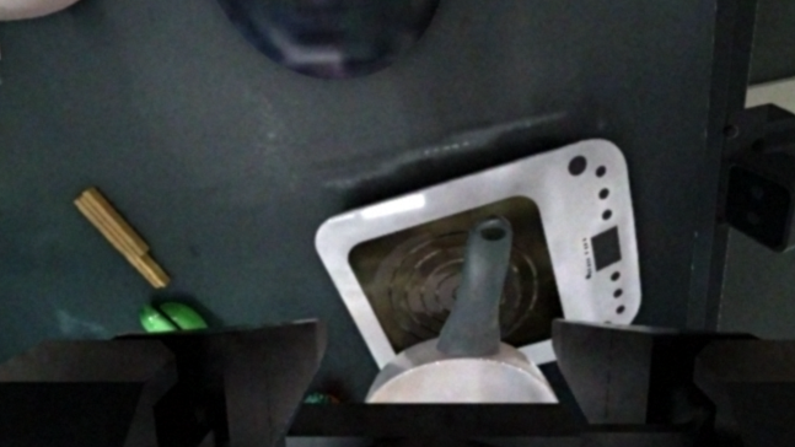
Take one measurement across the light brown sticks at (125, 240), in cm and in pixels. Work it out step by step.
Actual size ≈ 7.2 cm
Opposite edges: (82, 193), (166, 284)
Size in pixels = √((166 − 82)² + (284 − 193)²) = 124 px
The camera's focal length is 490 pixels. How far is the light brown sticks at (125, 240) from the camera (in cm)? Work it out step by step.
Distance = focal length × actual size / size in pixels = 490 × 7.2 / 124 = 28.5 cm
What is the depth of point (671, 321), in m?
0.362
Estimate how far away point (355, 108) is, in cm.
26.6
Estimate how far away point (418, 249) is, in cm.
27.6
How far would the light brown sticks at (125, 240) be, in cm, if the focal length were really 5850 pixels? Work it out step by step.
Distance = focal length × actual size / size in pixels = 5850 × 7.2 / 124 = 339.7 cm
